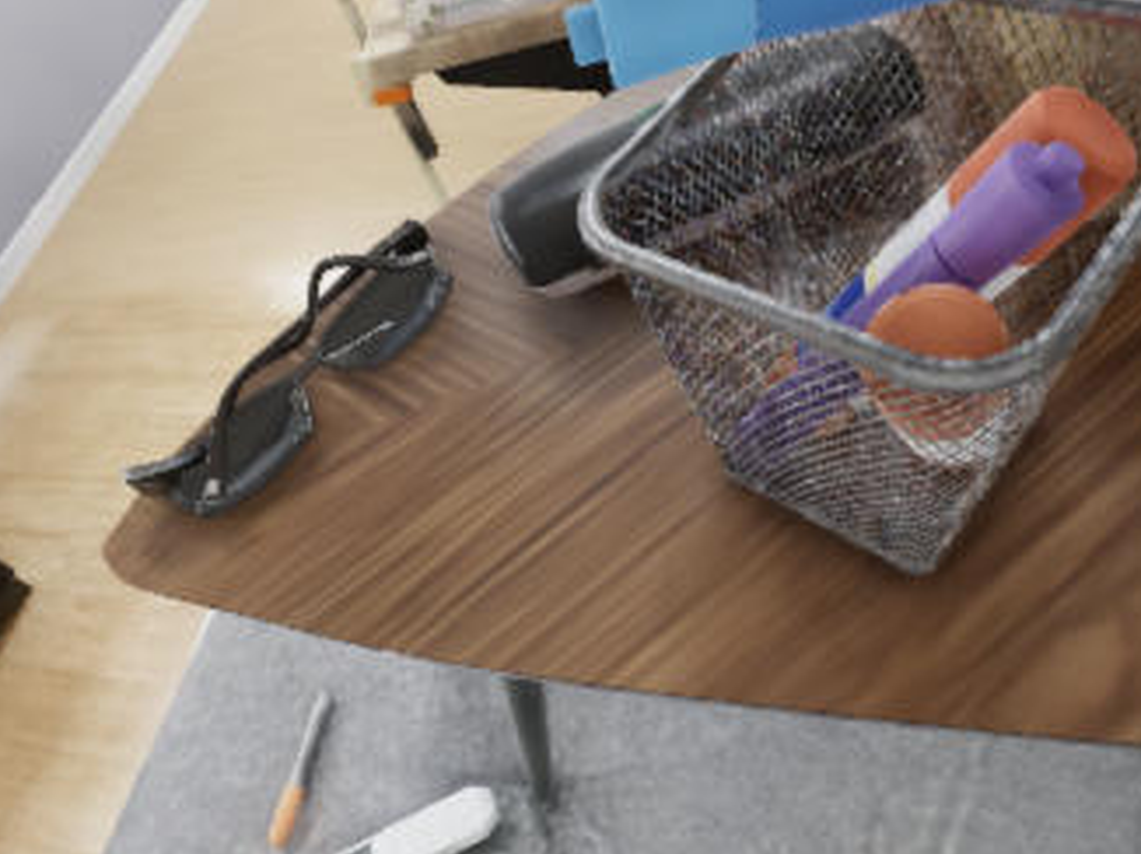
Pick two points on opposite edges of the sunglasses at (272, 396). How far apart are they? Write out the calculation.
Real span: about 13.7 cm
Edges: (171, 498), (429, 240)
Apparent span = sqrt((429 - 171)^2 + (498 - 240)^2) = 365 px
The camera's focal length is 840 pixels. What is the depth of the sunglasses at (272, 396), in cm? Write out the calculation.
Distance from the camera = focal length * real span / apparent span = 840 * 13.7 / 365 = 31.5 cm
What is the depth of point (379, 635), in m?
0.257
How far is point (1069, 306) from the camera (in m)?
0.130
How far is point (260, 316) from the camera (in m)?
1.886
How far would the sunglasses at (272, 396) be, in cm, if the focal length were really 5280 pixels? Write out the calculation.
Distance from the camera = focal length * real span / apparent span = 5280 * 13.7 / 365 = 198.2 cm
